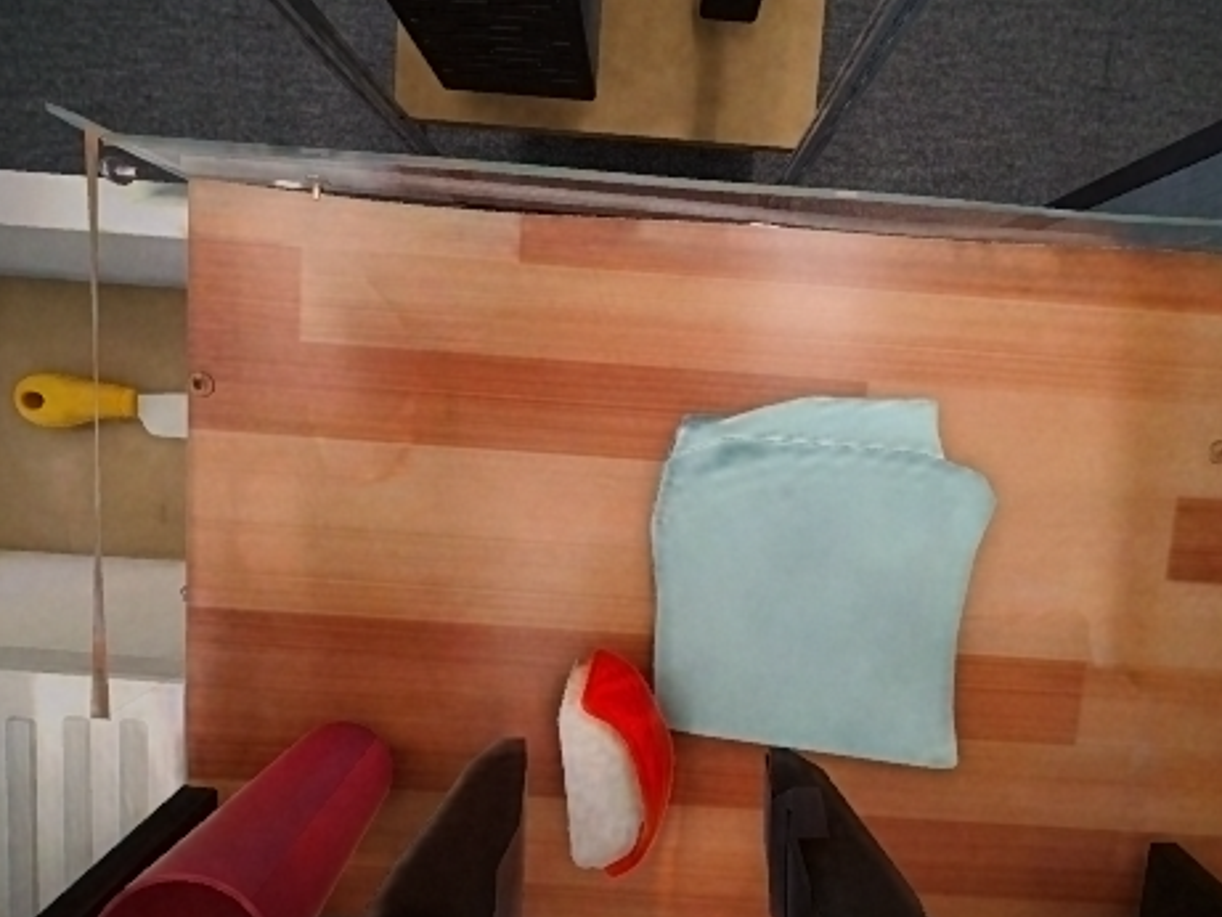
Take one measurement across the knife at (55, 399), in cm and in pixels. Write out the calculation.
Real size ≈ 2.7 cm
Opposite edges: (55, 373), (55, 426)
Size in the image = 426 − 373 = 53 px
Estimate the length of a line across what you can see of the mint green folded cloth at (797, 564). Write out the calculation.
Real size ≈ 10.3 cm
Opposite edges: (652, 544), (966, 588)
Size in the image = √((966 − 652)² + (588 − 544)²) = 317 px
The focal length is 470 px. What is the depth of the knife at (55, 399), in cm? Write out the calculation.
Depth = focal length × real size / size in the image = 470 × 2.7 / 53 = 23.9 cm
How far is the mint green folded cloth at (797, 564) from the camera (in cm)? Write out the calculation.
Depth = focal length × real size / size in the image = 470 × 10.3 / 317 = 15.3 cm
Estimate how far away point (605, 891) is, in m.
0.161
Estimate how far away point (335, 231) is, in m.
0.146
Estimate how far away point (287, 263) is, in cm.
14.6
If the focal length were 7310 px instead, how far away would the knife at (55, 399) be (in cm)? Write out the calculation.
Depth = focal length × real size / size in the image = 7310 × 2.7 / 53 = 372.4 cm
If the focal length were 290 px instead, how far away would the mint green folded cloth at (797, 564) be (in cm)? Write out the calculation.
Depth = focal length × real size / size in the image = 290 × 10.3 / 317 = 9.4 cm
